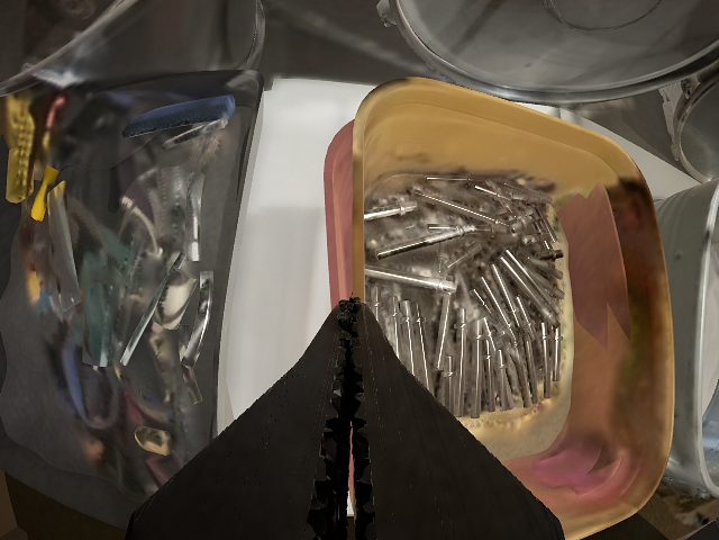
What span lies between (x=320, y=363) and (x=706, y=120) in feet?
1.659

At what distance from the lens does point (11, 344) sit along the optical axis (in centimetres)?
20.5

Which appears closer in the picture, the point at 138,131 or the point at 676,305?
the point at 676,305

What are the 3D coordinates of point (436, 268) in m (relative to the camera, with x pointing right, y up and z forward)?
(0.036, 0.001, 0.161)

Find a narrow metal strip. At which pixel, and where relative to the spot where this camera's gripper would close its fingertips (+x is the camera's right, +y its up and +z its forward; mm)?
(192, 204), offset (-116, 60, 128)

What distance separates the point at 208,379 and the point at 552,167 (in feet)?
0.804

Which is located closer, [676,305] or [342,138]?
[342,138]

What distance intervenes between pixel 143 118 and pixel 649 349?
36.6 cm

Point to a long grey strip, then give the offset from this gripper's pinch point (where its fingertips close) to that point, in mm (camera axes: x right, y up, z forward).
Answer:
(67, 291), offset (-227, -4, 111)

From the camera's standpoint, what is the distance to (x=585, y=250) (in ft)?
0.548

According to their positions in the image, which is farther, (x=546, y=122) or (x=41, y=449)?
(x=41, y=449)

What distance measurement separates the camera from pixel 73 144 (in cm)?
21.5

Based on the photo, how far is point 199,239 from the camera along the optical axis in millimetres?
228

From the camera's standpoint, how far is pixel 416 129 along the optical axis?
0.144 m

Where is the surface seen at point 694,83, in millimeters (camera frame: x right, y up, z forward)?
(361, 200, 216)

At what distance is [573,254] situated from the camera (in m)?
0.176

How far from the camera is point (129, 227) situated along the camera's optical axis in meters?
0.219

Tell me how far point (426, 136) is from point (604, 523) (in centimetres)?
18.5

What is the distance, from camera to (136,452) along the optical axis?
20.5 centimetres
